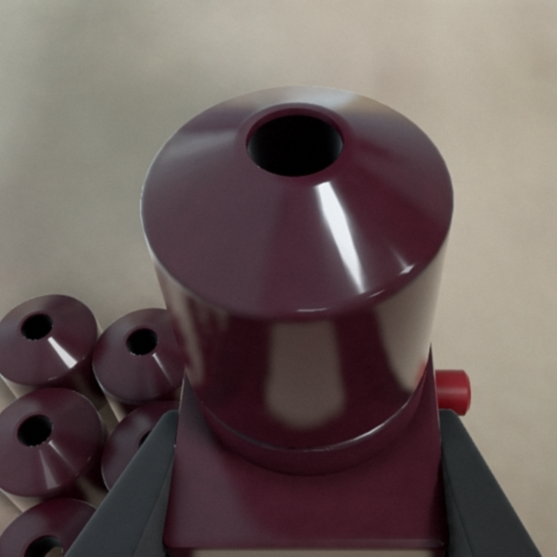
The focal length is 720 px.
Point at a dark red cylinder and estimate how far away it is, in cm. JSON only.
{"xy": [316, 279], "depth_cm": 6.0}
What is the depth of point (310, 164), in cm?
7.1
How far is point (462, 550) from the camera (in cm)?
7.7
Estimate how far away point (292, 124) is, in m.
0.067
